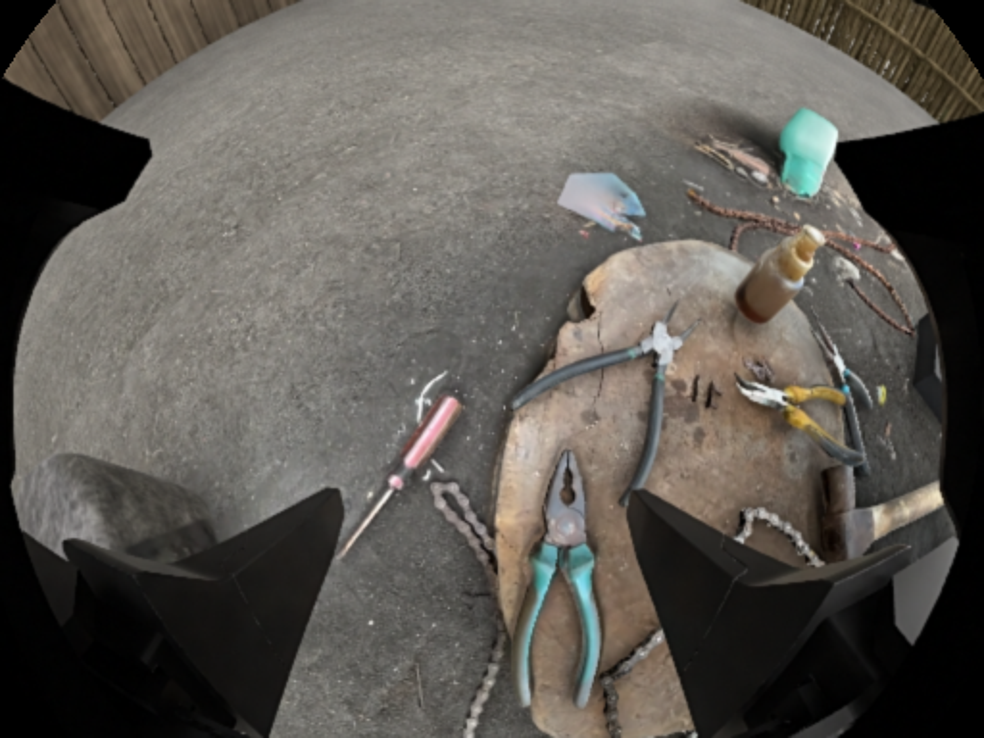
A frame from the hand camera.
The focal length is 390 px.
Query: What 3D move, in the hand's own frame, puts the fingertips on the brownish bottle near (758, 302)? Answer in m.
Result: 0.209 to the right, then 0.049 up, then 0.165 forward
Query: How far is the silver bicycle chain near (489, 683) from the fingertips, broken down into sideways, up-down and forward-back? Answer in m.
Result: 0.000 to the right, then 0.200 down, then 0.050 forward
Query: I need the approach-axis distance from the fingertips to the plastic scrap near (589, 195). Answer in m.
Result: 0.339
